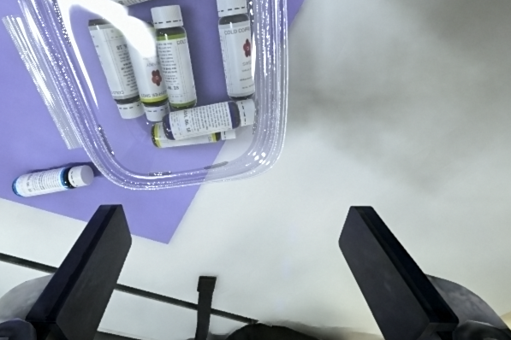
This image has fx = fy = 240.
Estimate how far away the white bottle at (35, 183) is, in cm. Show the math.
Actual size ≈ 6.2 cm
Opposite edges: (12, 188), (68, 178)
Size in pixels = √((68 - 12)² + (188 - 178)²) = 57 px
Depth = focal length · actual size / size in pixels = 240 · 6.2 / 57 = 26.1 cm
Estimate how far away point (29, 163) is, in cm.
25.8
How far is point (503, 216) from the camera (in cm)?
32.0
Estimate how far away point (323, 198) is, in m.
0.296
